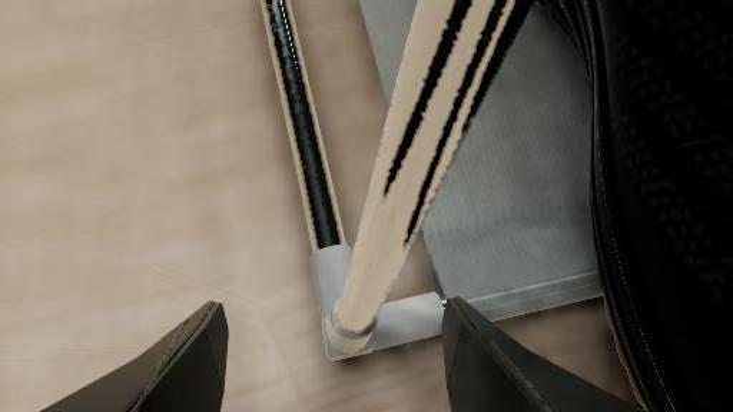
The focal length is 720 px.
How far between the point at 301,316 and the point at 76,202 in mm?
77

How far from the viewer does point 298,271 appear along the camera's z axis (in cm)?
21.3

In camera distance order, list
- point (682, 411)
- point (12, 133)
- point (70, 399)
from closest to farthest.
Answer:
point (70, 399), point (682, 411), point (12, 133)

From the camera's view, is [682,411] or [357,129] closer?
[682,411]

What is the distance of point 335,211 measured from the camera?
0.21 m

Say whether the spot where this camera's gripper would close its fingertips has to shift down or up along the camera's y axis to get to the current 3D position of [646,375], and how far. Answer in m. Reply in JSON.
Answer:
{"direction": "down", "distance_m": 0.025}

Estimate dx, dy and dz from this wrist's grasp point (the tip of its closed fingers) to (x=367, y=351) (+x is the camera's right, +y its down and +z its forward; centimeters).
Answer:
(0.7, 2.2, 5.3)

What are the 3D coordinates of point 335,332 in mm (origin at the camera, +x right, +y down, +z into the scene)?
(-8, 32, 181)

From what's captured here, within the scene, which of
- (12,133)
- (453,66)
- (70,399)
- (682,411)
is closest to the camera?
(453,66)

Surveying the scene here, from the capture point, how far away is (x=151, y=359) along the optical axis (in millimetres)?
108

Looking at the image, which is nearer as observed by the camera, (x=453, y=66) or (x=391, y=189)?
(x=453, y=66)

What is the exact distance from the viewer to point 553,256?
208 millimetres

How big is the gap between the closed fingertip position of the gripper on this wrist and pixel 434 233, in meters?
0.07

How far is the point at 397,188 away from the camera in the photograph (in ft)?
0.31

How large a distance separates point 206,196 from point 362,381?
73 millimetres

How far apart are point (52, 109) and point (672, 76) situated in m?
0.18

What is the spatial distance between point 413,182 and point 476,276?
4.67 inches

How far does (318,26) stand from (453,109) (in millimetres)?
180

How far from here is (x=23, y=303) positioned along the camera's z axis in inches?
8.06

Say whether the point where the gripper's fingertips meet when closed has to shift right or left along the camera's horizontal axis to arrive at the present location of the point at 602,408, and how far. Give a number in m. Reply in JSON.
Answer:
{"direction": "right", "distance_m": 0.035}

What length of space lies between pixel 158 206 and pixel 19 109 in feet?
0.18

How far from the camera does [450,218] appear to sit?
21.4 cm

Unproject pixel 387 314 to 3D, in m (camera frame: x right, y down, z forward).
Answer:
(0.006, 0.030, 0.197)

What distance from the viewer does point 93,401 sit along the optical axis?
0.09 metres

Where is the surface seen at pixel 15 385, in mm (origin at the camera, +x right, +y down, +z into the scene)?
(-96, 49, 197)

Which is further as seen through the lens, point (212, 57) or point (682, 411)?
point (212, 57)

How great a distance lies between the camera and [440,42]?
6.4cm
